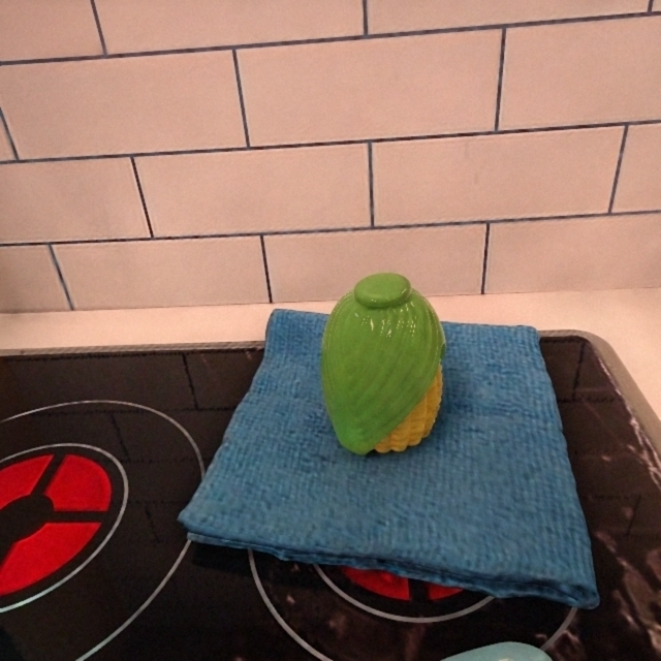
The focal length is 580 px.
[request] What's the z-distance of the spot at pixel column 513, row 569 from the camera, in millimeters?
[reply] 132 millimetres
[request] Which is nearer in depth, the blue cloth at column 512, row 530 or the spot at pixel column 602, row 102?
[reply] the blue cloth at column 512, row 530
[request] Along the viewing direction, how far away is the spot at pixel column 120, row 179, in millimeters?
[reply] 246 millimetres
